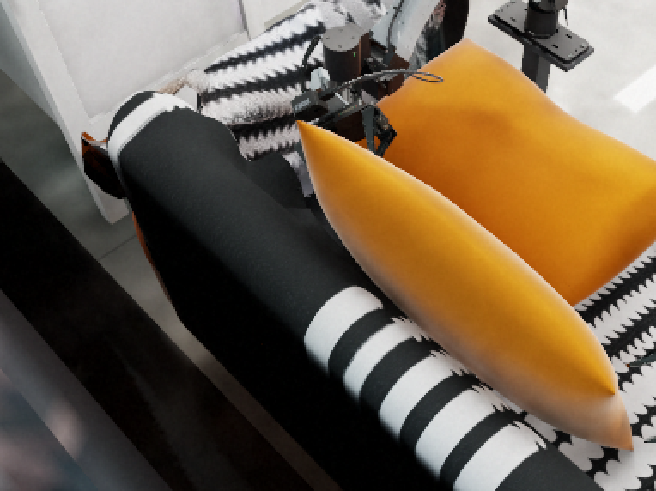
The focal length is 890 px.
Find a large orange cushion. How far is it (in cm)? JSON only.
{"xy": [443, 282], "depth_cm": 105.4}
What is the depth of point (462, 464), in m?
1.022
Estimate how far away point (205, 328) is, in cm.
158.4
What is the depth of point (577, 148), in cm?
142.9
